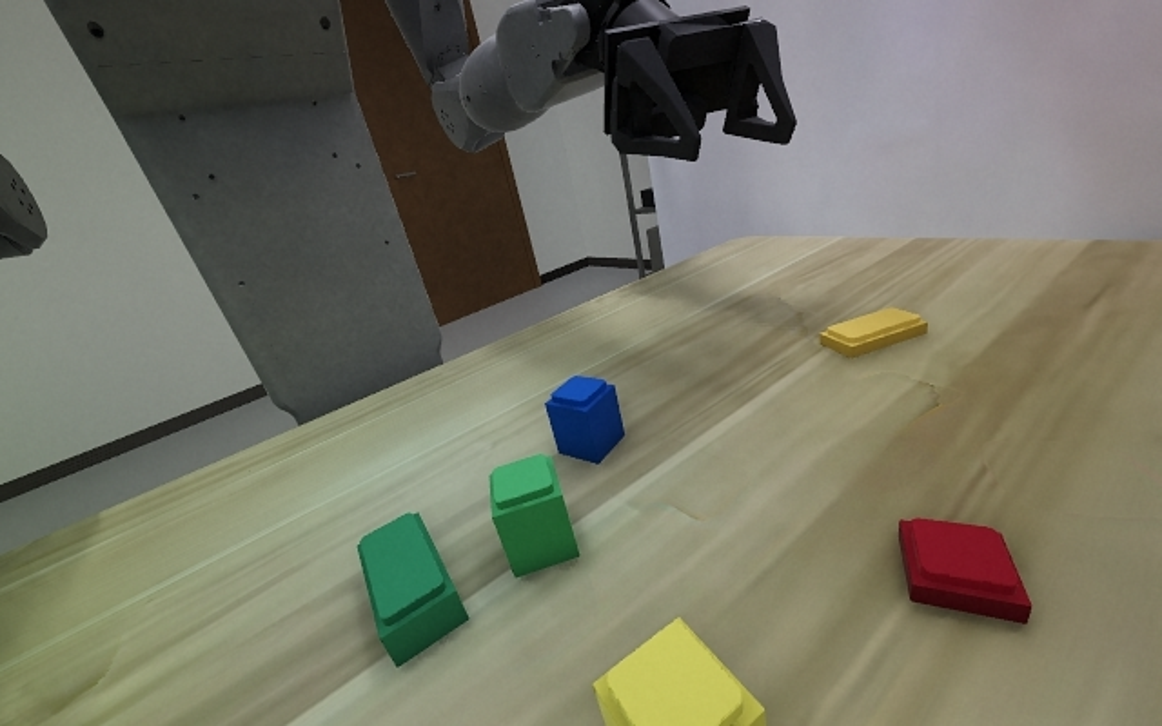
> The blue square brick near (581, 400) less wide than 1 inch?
Nope
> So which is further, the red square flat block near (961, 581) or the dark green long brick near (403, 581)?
The dark green long brick
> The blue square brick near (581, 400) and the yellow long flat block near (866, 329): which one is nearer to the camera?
The blue square brick
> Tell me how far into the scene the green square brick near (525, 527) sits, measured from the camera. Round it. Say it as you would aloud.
Eight inches
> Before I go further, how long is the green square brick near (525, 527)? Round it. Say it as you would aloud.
Two inches
